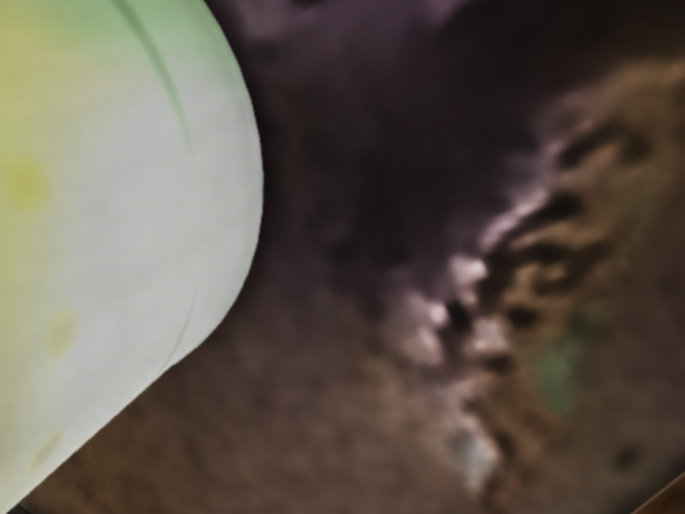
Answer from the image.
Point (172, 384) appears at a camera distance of 30.5 centimetres.
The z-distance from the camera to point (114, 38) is 21.2 centimetres.
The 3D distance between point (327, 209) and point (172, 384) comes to 8.7 centimetres.
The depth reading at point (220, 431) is 30.5 centimetres.
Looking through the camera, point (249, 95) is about 26.1 centimetres away.
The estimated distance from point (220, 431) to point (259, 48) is 12.8 centimetres.
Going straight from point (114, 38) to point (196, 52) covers 3.3 centimetres.
